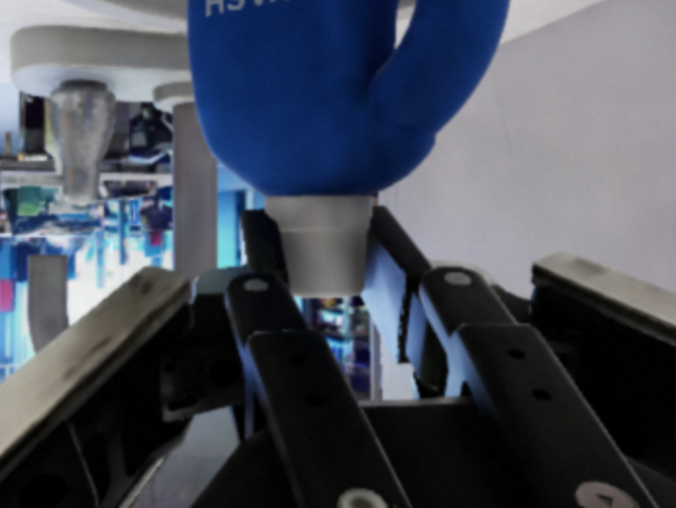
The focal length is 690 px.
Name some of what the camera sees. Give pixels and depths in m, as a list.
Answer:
- tap knob (79, 140): 0.257 m

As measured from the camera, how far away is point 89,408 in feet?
0.31

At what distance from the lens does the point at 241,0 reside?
15.1cm

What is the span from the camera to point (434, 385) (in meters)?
0.14

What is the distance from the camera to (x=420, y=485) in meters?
0.09

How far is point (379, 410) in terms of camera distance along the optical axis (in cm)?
10.3

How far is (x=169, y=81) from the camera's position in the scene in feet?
0.88

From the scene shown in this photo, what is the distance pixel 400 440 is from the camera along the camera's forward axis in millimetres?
97

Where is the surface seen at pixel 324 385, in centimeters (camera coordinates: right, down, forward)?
(-0.4, 1.7, 9.4)

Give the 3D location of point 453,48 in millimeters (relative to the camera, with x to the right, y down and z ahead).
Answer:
(20, -42, 143)

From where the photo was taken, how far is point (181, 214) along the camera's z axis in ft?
0.92
